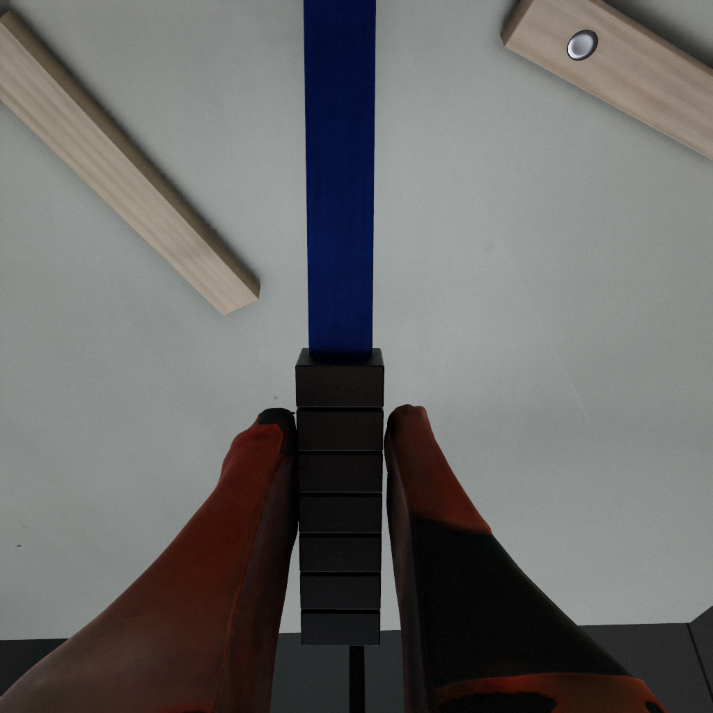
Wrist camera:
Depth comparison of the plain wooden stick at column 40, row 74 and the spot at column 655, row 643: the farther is the spot at column 655, row 643.
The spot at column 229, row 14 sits 5.9 inches from the camera.
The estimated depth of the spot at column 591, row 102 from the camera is 6.6 inches.
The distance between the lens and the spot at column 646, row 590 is 19.6 inches.
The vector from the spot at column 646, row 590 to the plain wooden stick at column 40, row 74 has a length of 21.5 inches.
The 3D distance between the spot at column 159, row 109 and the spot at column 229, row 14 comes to 1.4 inches.
